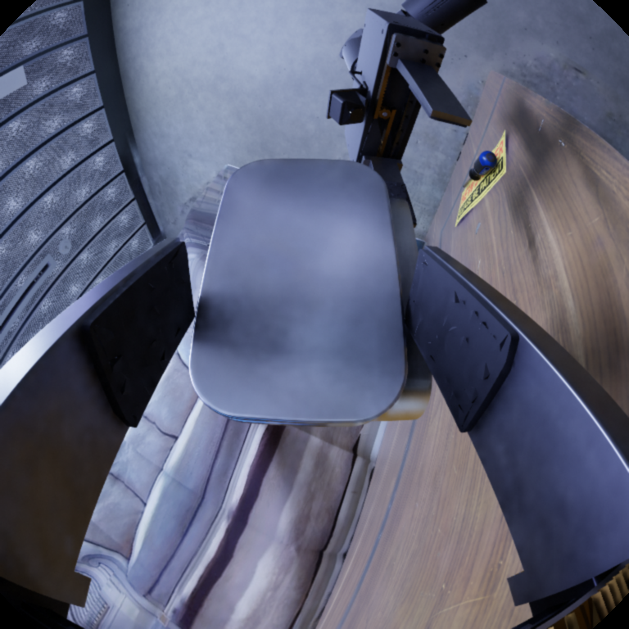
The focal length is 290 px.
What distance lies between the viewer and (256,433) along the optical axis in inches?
21.09

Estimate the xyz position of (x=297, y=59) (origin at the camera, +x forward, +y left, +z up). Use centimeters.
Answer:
(68.5, 5.5, 83.2)

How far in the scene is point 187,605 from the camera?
0.318 metres

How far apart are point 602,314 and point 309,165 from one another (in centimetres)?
20.0

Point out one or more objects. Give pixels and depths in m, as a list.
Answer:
- screwdriver (489,163): 0.381 m
- flat grey box (335,278): 0.083 m
- yellow bumper sticker (481,187): 0.454 m

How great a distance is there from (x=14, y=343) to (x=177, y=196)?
1186 millimetres

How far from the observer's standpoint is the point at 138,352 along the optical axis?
1.92 inches

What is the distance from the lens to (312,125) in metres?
0.878

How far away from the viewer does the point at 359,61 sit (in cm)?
19.8

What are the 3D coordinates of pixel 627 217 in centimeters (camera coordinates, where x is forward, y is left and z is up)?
(10.2, -20.9, 6.5)

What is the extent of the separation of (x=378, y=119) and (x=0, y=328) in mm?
1567

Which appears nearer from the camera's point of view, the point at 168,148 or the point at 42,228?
the point at 42,228

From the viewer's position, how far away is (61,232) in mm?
969

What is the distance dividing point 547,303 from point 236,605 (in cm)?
67.1

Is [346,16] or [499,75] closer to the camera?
[499,75]

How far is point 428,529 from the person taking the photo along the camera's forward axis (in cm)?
23.5

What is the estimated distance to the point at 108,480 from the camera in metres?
0.497

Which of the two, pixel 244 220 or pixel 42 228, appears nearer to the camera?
pixel 244 220
